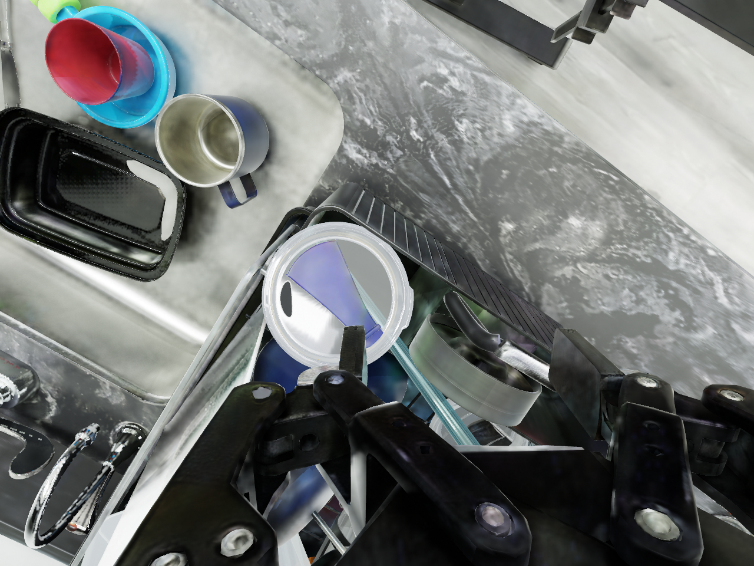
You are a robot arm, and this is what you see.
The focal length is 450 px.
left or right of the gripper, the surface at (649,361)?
Right
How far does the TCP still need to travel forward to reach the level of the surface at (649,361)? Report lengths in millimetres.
Approximately 249 millimetres
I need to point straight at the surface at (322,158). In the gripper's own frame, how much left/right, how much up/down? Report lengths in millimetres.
Left 87 millimetres, up 55 millimetres
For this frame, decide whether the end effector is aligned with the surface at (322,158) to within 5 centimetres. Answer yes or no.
No
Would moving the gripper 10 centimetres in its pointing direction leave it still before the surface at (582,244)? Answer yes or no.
Yes
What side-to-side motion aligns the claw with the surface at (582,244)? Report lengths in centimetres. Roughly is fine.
Right 17 centimetres
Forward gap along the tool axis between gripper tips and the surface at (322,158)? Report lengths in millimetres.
Approximately 404 millimetres
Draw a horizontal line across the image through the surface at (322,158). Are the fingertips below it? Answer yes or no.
Yes
